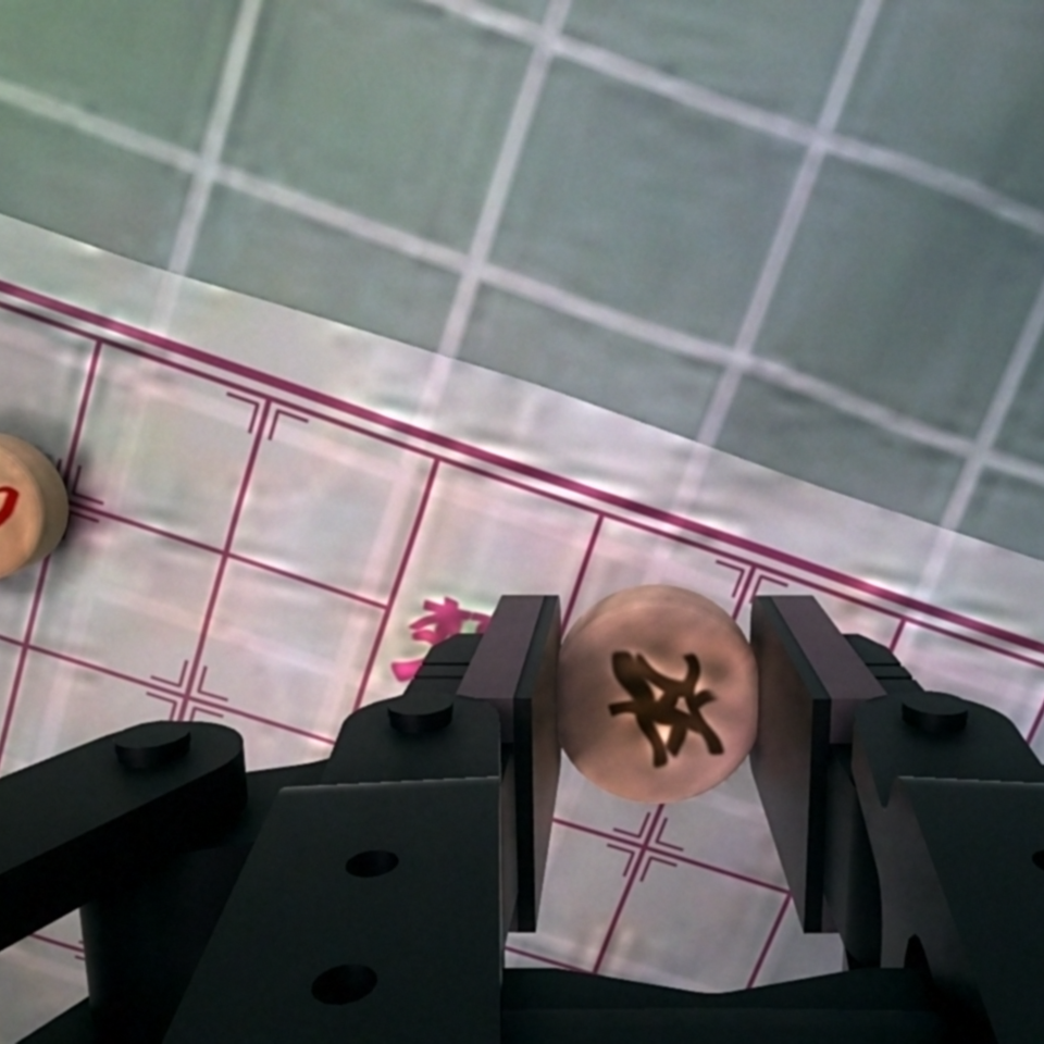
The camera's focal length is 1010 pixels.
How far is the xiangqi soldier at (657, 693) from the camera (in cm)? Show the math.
Actual size ≈ 2.6 cm
Edge pixels: (657, 584), (657, 803)
Apparent size = 803 − 584 = 219 px
Depth = focal length × actual size ÷ apparent size = 1010 × 2.6 ÷ 219 = 12.0 cm
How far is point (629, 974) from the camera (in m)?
0.200
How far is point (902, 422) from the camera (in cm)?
18.0
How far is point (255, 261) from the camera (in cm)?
17.5
